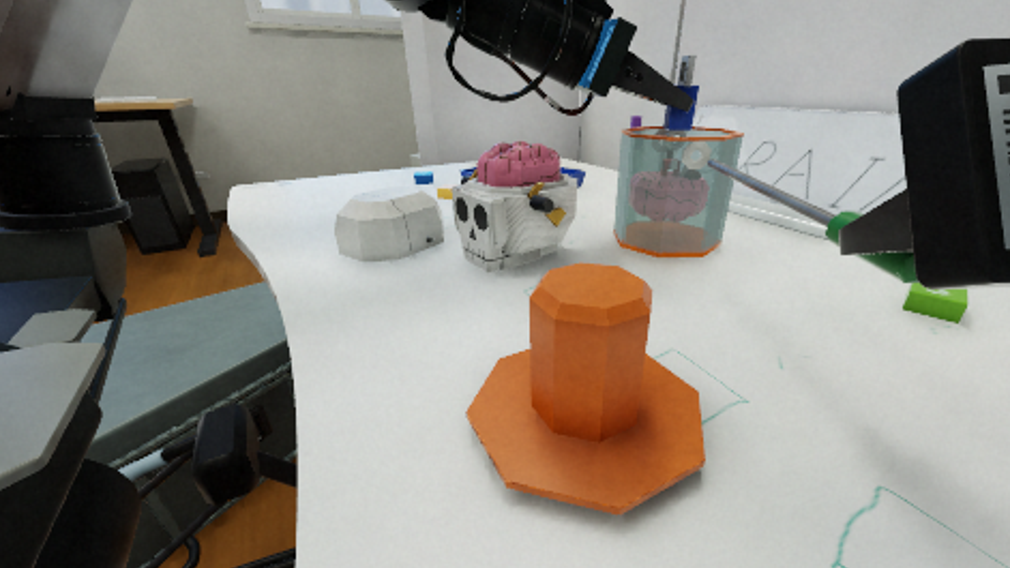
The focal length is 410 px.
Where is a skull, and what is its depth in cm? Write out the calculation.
Position in the image: (528, 230)
Edges: (455, 220), (574, 220)
Size in pixels = 574 − 455 = 119 px
Physical size ≈ 10.4 cm
Distance from the camera = focal length × physical size / size in pixels = 410 × 10.4 / 119 = 35.8 cm
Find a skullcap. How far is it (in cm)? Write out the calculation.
Position in the image: (369, 232)
Edges: (334, 235), (441, 213)
Size in pixels = √((441 − 334)² + (235 − 213)²) = 109 px
Physical size ≈ 9.9 cm
Distance from the camera = focal length × physical size / size in pixels = 410 × 9.9 / 109 = 37.2 cm
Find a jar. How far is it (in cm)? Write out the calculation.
Position in the image: (663, 223)
Edges: (617, 186), (731, 195)
Size in pixels = √((731 − 617)² + (195 − 186)²) = 114 px
Physical size ≈ 10.1 cm
Distance from the camera = focal length × physical size / size in pixels = 410 × 10.1 / 114 = 36.3 cm
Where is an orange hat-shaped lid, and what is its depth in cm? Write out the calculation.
Position in the image: (595, 391)
Edges: (529, 301), (642, 501)
Size in pixels = √((642 − 529)² + (501 − 301)²) = 230 px
Physical size ≈ 8.5 cm
Distance from the camera = focal length × physical size / size in pixels = 410 × 8.5 / 230 = 15.2 cm
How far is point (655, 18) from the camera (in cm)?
65.0
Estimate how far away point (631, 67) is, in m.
0.332
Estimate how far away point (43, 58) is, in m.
0.329
